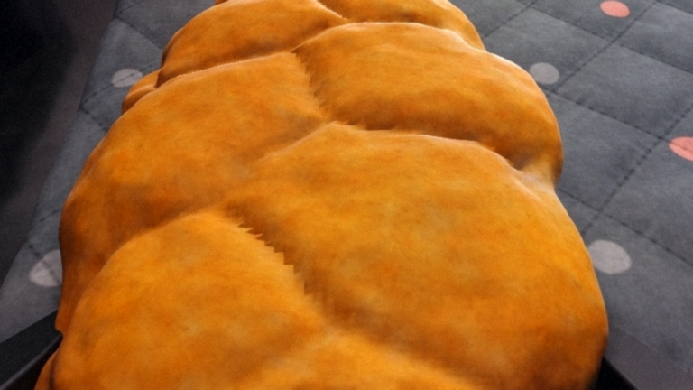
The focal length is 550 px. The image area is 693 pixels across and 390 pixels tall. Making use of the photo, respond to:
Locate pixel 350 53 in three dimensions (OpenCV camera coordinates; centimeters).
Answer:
(0.1, -2.5, 9.8)

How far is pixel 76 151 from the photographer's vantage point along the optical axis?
14.7 cm

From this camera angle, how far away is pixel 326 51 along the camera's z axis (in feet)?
0.324

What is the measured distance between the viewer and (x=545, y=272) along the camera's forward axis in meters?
0.066

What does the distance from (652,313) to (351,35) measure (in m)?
0.087

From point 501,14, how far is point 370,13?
0.322ft

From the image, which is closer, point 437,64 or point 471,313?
point 471,313

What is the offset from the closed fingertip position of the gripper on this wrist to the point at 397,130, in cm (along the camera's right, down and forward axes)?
(1.3, -3.1, 0.3)

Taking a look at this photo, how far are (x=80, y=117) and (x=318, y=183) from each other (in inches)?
4.34

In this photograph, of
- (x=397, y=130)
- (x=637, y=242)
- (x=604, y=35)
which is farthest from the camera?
(x=604, y=35)

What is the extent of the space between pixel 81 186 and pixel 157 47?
0.110m

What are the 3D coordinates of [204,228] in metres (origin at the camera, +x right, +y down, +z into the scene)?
(-0.019, 0.004, 0.071)

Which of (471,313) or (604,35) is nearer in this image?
(471,313)

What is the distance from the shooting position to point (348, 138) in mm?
84

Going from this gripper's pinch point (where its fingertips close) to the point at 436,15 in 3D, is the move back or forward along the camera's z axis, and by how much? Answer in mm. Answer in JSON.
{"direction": "forward", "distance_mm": 30}

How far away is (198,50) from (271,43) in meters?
0.014

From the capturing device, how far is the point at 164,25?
185mm

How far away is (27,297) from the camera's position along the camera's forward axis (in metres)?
0.118

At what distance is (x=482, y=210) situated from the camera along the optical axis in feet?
0.234

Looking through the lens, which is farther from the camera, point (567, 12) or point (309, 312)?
point (567, 12)

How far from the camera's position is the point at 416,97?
8.8 cm

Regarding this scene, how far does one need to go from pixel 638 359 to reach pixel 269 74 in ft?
0.229

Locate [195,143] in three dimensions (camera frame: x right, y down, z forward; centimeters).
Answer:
(-2.3, -0.8, 8.1)

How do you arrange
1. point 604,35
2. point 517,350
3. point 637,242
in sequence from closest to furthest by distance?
point 517,350 → point 637,242 → point 604,35

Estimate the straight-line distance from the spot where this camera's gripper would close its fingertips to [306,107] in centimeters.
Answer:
3.6

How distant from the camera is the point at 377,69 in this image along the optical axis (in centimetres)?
9.4

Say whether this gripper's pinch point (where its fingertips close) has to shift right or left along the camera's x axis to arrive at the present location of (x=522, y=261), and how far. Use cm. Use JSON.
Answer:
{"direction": "right", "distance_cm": 2.6}
